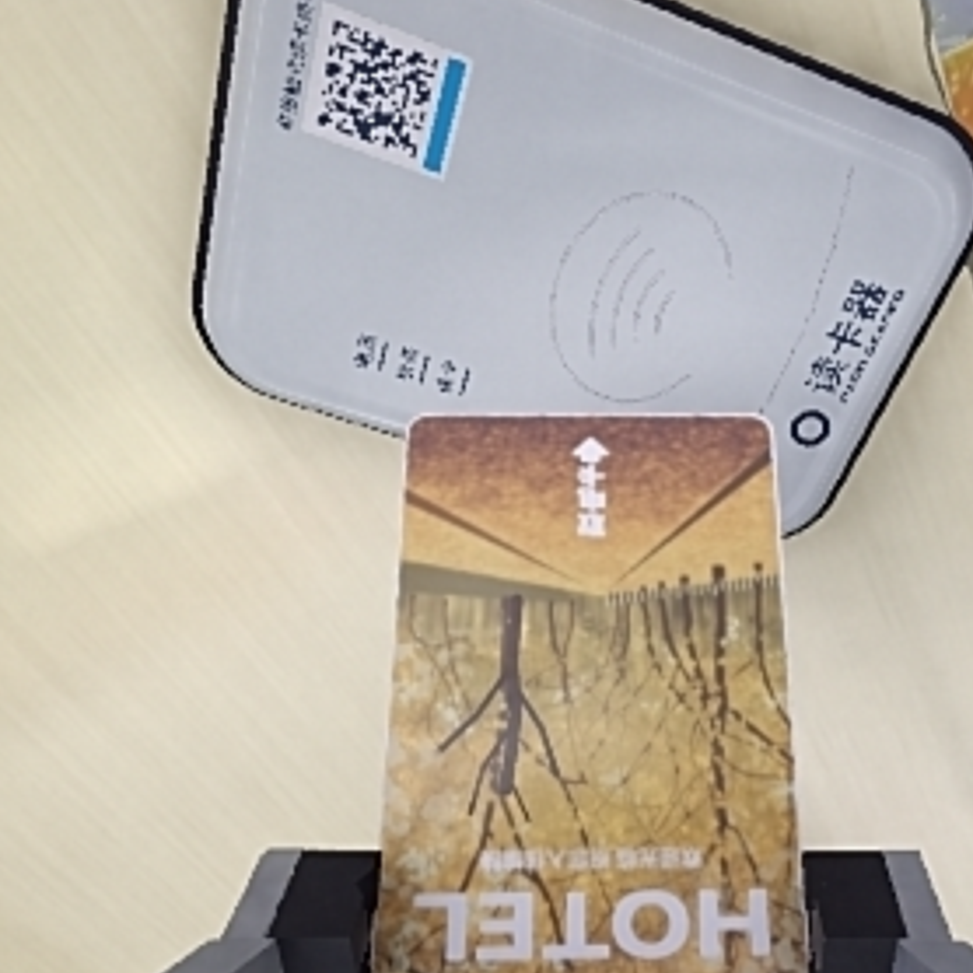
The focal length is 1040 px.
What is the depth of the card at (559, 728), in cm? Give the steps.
True size ~ 5.4 cm
Opposite edges: (385, 728), (794, 728)
Size in the image = 794 - 385 = 409 px
Distance from the camera = focal length * true size / size in the image = 1040 * 5.4 / 409 = 13.7 cm
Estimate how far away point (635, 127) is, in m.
0.173
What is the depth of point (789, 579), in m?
0.252
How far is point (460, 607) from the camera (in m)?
0.143
